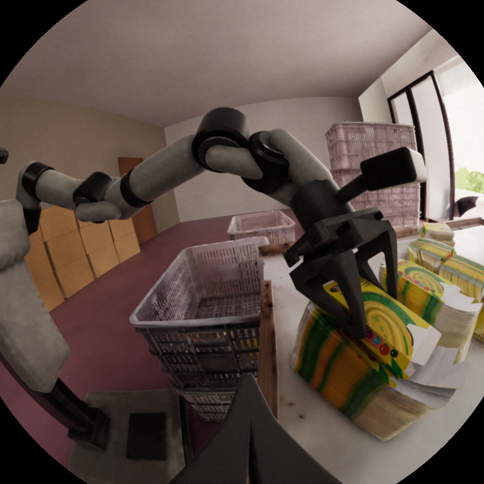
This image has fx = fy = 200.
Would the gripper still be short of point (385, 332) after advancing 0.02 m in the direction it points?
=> yes
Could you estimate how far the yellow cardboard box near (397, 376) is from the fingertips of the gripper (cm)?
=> about 12.9 cm
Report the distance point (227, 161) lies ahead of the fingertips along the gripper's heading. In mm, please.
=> about 133 mm
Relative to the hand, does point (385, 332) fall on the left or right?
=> right
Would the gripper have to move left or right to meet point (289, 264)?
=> right
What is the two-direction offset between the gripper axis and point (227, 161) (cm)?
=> 1.6 cm to the left; 11.6 cm up
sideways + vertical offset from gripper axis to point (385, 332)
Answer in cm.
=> 11.5 cm to the right; 1.9 cm down
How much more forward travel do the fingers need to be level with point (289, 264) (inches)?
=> about 4.4 in
